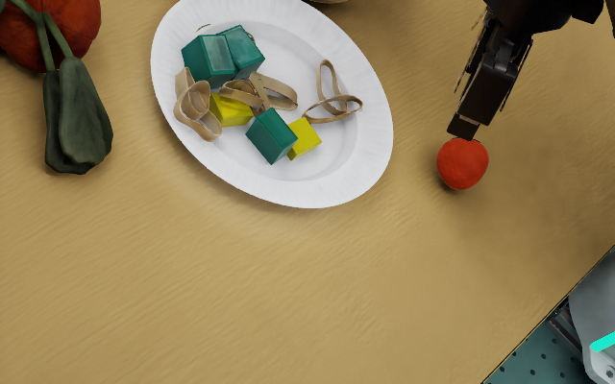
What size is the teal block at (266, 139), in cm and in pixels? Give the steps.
True span ≈ 3.3 cm
Opposite edges: (256, 148), (286, 123)
Span in pixels = √((286 - 256)² + (148 - 123)²) = 39 px
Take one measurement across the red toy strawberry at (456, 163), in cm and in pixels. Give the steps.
True span ≈ 4.5 cm
Opposite edges: (436, 163), (487, 163)
Span in pixels = 487 - 436 = 51 px
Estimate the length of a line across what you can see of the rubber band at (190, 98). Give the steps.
True span ≈ 6.1 cm
Opposite edges: (182, 69), (203, 139)
Span in pixels = √((203 - 182)² + (139 - 69)²) = 73 px
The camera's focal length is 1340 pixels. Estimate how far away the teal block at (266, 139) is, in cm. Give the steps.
Distance from the camera = focal length · true span / span in pixels = 1340 · 3.3 / 39 = 113.4 cm
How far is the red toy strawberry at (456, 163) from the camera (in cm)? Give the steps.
Distance from the camera = focal length · true span / span in pixels = 1340 · 4.5 / 51 = 118.2 cm
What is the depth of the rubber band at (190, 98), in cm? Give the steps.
Distance from the camera = focal length · true span / span in pixels = 1340 · 6.1 / 73 = 112.0 cm
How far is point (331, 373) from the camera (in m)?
1.032
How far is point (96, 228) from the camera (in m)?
0.994
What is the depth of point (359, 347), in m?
1.058
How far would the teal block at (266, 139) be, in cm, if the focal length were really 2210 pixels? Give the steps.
Distance from the camera = focal length · true span / span in pixels = 2210 · 3.3 / 39 = 187.0 cm
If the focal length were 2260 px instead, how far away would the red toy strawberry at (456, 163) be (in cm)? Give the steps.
Distance from the camera = focal length · true span / span in pixels = 2260 · 4.5 / 51 = 199.4 cm
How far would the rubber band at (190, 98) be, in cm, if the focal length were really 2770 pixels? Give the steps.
Distance from the camera = focal length · true span / span in pixels = 2770 · 6.1 / 73 = 231.5 cm
